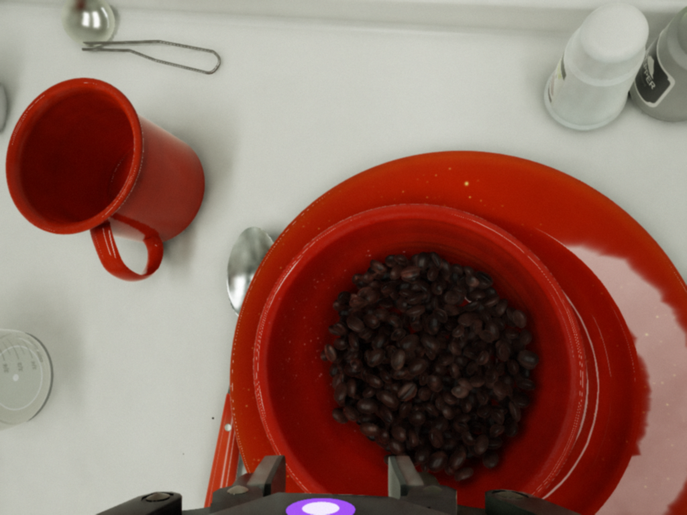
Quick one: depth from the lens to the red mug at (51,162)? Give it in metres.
0.325
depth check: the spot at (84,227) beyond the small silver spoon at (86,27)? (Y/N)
N
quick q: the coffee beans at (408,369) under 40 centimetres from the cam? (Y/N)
Y
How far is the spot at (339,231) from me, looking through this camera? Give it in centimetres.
27.3
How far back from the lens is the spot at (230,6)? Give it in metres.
0.358
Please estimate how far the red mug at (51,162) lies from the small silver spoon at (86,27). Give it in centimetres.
13.7
